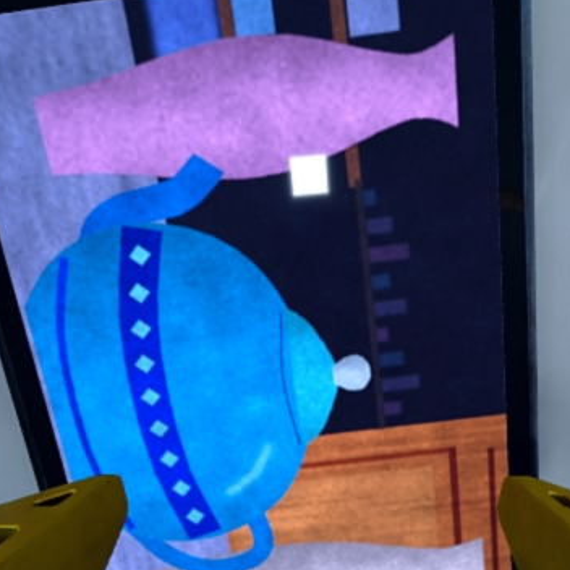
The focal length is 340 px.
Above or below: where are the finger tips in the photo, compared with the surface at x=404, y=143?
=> The finger tips appear below the surface at x=404, y=143 in the photo.
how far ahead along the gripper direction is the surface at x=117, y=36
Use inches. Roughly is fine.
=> 2in in the pointing direction.
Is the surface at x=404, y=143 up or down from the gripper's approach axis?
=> Go up.
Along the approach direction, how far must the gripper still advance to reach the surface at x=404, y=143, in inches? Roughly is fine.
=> Roughly 2in ahead of the tips.
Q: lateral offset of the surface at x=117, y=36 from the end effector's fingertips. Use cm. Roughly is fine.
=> Close to 5cm left.
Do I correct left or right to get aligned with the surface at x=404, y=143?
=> Right.
